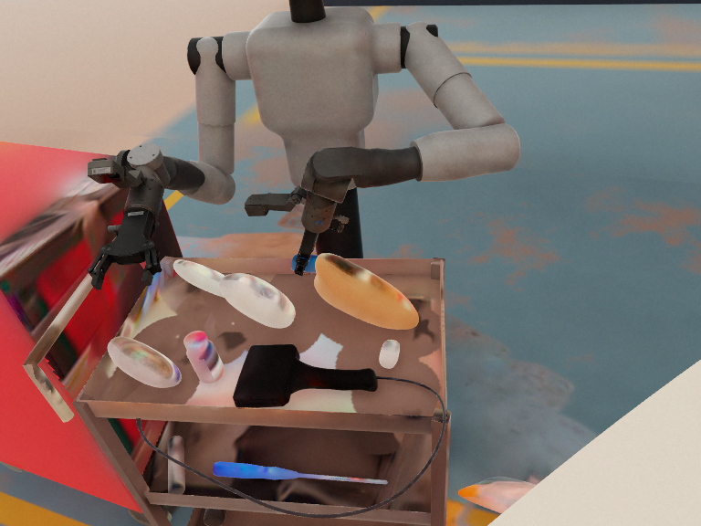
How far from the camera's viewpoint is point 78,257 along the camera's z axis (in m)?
1.079

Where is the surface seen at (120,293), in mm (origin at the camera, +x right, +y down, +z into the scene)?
(-516, 69, 1211)

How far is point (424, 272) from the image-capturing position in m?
1.172

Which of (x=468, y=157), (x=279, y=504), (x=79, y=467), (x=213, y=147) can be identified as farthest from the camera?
(x=79, y=467)

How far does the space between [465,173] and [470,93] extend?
16.4 centimetres

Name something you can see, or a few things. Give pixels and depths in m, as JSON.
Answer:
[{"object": "thin dark cable", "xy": [139, 423], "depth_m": 0.796}, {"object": "small whitish capsule", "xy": [387, 348], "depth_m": 0.958}, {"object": "blue screwdriver", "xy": [220, 467], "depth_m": 1.158}]

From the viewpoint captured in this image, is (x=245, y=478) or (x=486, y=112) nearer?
(x=486, y=112)

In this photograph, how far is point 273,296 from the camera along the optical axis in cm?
95.9

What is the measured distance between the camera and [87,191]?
3.755 feet

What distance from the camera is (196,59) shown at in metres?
1.163

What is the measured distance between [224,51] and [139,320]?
59.6 centimetres

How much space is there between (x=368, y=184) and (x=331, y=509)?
2.089 ft

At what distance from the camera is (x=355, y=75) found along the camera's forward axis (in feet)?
3.594

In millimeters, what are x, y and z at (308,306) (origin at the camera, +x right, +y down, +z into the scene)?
(-87, 91, 1130)

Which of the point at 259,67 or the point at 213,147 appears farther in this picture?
the point at 213,147

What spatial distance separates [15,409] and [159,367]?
1.911ft

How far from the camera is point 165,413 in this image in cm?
92.0

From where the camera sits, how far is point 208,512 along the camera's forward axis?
1.374 meters
